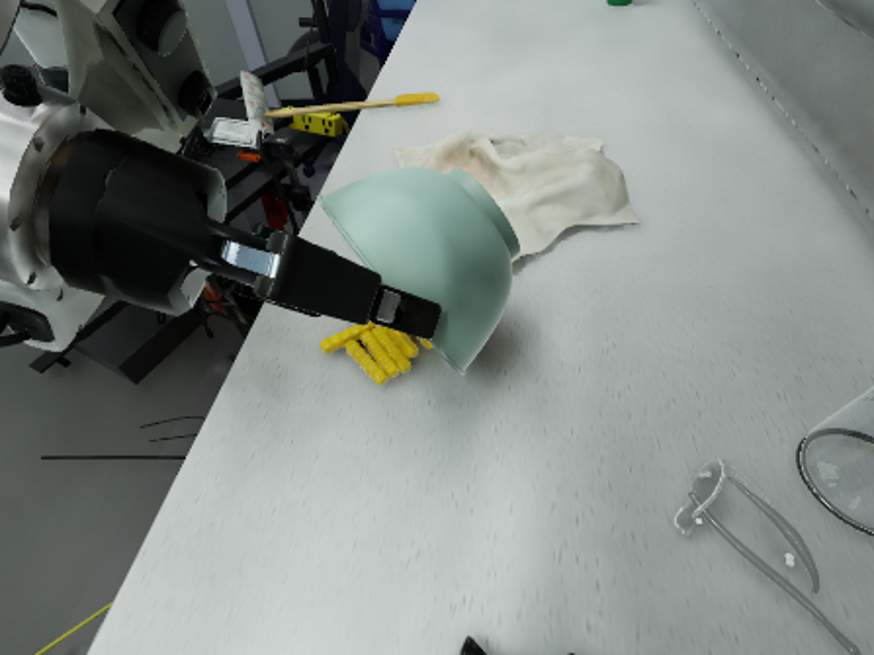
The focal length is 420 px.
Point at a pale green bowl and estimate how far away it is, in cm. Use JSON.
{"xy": [409, 237], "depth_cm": 24.2}
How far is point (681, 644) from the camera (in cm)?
23.3
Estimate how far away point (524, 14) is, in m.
0.922
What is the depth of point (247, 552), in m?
0.280
